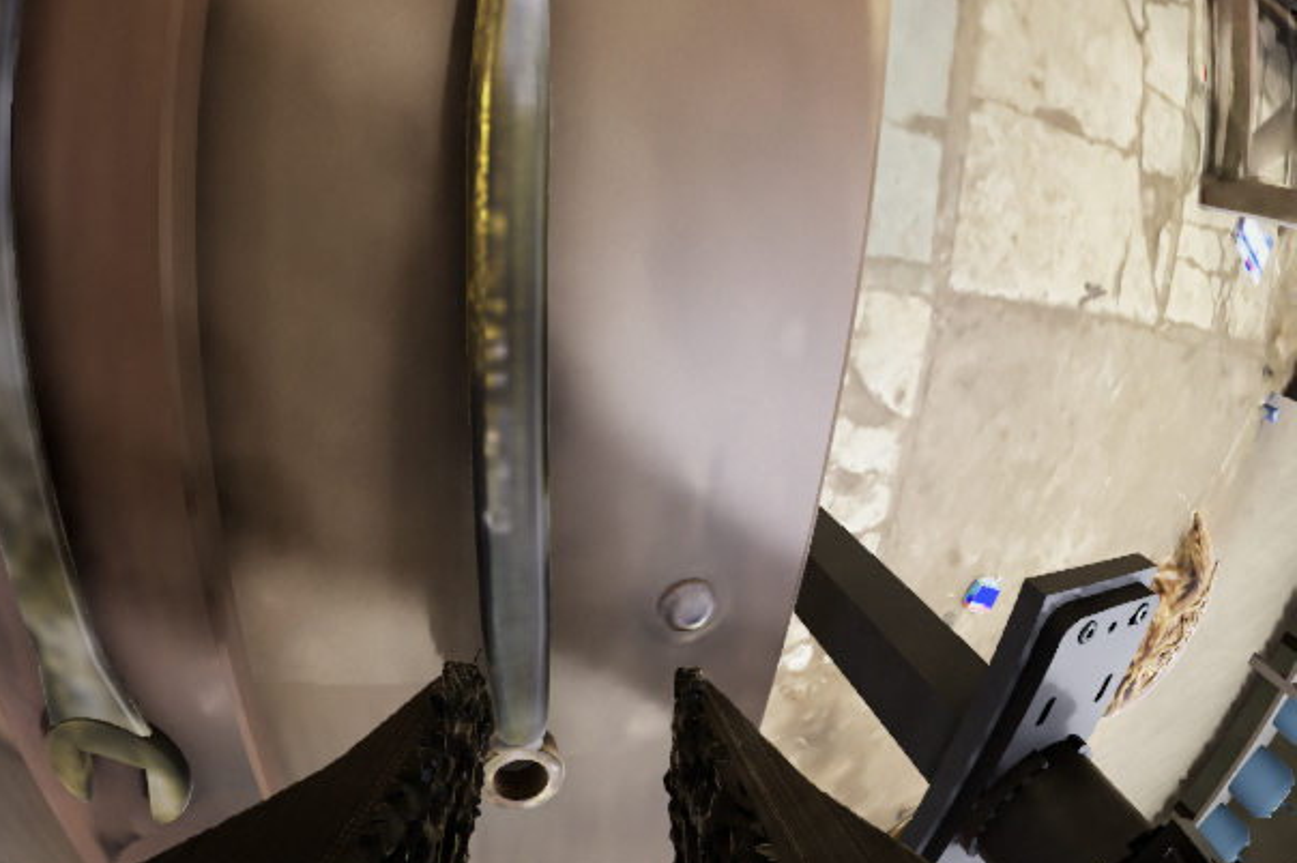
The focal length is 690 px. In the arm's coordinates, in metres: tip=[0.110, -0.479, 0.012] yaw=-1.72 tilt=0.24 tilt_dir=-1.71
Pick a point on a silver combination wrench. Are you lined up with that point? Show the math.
Silver combination wrench: at (5, 402)
Going straight down, the gripper lands at: (537, 569)
Offset right in the image ≈ -0.098 m
Offset up in the image ≈ 0.039 m
Image right, in the arm's axes = (cos(yaw), sin(yaw)) = (cos(-1.72), sin(-1.72)) = (-0.149, -0.989)
Image up, in the arm's axes = (-sin(yaw), cos(yaw)) = (0.989, -0.149)
Move = offset right × image right + offset up × image up = -0.098 × (-0.149, -0.989) + 0.039 × (0.989, -0.149) = (0.053, 0.091) m
Goal = tip + move = (0.110, -0.479) + (0.053, 0.091) = (0.163, -0.388) m
Length of the move = √(0.053² + 0.091²) = 0.105 m
Lined up (within 0.02 m)? 0.105 ≥ 0.02, so no
